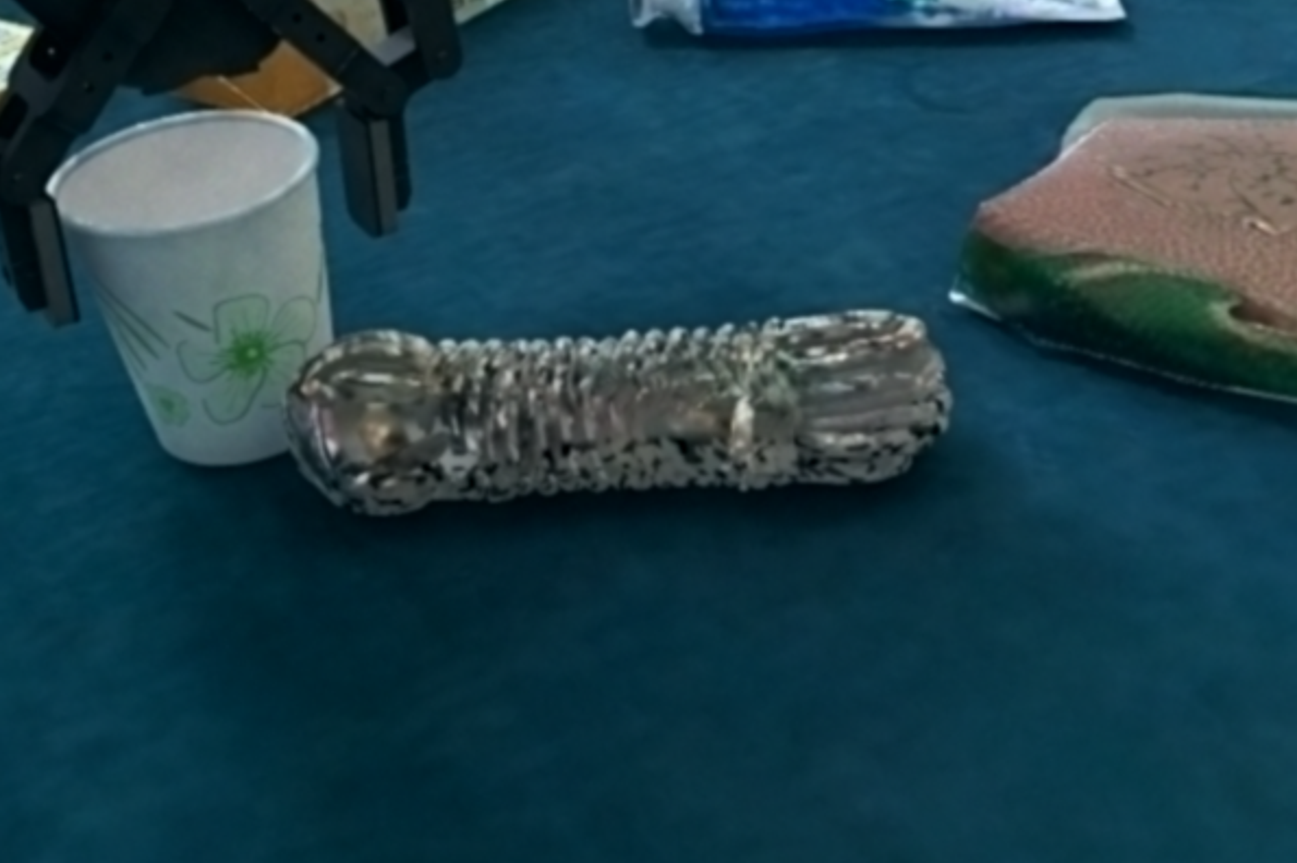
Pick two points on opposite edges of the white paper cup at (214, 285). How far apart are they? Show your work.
Actual span: about 6.2 cm
Edges: (111, 331), (322, 238)
Span in the image = sqrt((322 - 111)^2 + (331 - 238)^2) = 231 px
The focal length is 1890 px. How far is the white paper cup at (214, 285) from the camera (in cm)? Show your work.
Distance = focal length * actual span / span in the image = 1890 * 6.2 / 231 = 50.7 cm
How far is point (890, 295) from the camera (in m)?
0.598
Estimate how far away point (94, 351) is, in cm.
60.0
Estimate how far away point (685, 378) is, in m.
0.493
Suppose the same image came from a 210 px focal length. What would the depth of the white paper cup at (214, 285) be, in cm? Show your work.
Distance = focal length * actual span / span in the image = 210 * 6.2 / 231 = 5.6 cm
